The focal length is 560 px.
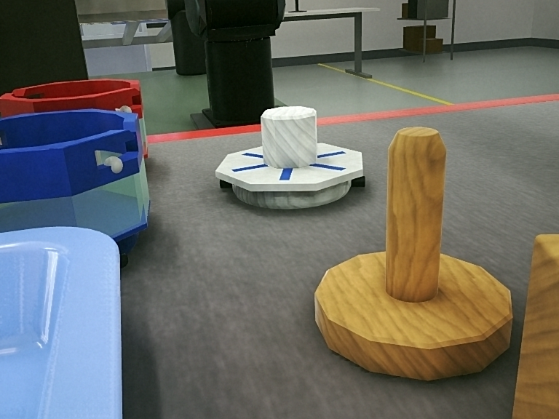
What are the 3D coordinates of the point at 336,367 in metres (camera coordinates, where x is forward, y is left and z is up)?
(0.158, -0.016, -0.045)

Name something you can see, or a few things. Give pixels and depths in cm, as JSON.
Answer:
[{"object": "wooden peg stand", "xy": [408, 305], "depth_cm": 16.5}, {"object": "tub lid", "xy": [288, 161], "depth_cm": 28.5}]

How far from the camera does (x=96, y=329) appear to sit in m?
0.124

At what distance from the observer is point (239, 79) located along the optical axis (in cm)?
58.6

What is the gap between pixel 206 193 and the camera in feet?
1.000

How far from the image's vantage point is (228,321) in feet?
0.600

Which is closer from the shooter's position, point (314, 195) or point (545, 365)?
point (545, 365)

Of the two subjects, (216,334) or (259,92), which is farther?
(259,92)

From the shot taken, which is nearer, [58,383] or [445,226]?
[58,383]

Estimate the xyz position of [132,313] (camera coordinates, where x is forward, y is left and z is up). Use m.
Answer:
(0.191, 0.050, -0.036)

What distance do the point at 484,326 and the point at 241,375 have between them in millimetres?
68

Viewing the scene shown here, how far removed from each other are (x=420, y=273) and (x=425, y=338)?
2.1 cm

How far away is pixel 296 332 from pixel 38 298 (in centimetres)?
8.0

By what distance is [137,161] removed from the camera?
0.724 ft

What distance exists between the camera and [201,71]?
1063 mm

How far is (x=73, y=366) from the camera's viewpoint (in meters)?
0.111

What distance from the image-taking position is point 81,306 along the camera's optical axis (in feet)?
0.437

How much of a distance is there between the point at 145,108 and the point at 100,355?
0.692 metres
